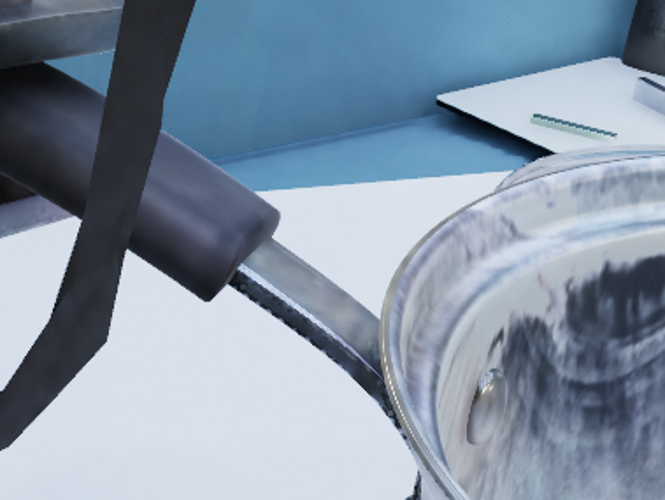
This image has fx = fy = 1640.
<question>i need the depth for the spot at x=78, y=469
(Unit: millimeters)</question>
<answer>347 millimeters</answer>
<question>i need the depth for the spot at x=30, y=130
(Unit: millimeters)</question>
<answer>211 millimeters</answer>
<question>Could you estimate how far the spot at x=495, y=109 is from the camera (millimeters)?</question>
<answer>1107 millimeters</answer>
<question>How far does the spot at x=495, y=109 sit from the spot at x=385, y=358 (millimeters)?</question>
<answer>936 millimeters</answer>
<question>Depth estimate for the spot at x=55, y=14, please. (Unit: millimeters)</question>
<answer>206 millimeters</answer>
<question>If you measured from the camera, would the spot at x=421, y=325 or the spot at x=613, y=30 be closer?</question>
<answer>The spot at x=421, y=325</answer>
